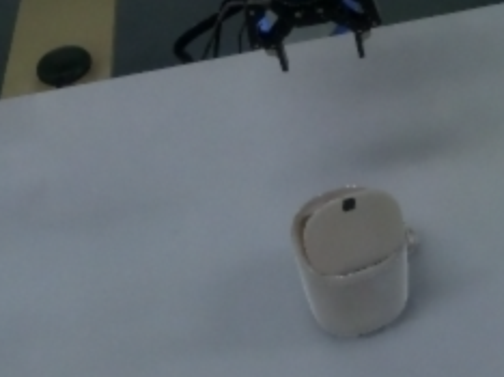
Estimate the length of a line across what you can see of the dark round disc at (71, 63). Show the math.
Real size: about 10.0 cm
Edge pixels: (36, 75), (90, 57)
Size in the image = sqrt((90 - 36)^2 + (75 - 57)^2) = 57 px
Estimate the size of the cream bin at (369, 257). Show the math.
Real size: about 18.1 cm
Edge pixels: (337, 189), (372, 331)
Size in the image = sqrt((372 - 337)^2 + (331 - 189)^2) = 146 px
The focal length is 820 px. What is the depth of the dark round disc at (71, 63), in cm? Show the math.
Depth = focal length * real size / size in the image = 820 * 10.0 / 57 = 143.9 cm
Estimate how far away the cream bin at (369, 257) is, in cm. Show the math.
Depth = focal length * real size / size in the image = 820 * 18.1 / 146 = 101.7 cm
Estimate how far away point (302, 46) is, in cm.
144.1
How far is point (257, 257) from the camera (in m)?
1.126
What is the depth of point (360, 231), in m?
0.903
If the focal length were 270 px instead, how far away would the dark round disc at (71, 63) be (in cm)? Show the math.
Depth = focal length * real size / size in the image = 270 * 10.0 / 57 = 47.4 cm
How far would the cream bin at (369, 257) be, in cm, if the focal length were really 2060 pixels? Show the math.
Depth = focal length * real size / size in the image = 2060 * 18.1 / 146 = 255.4 cm
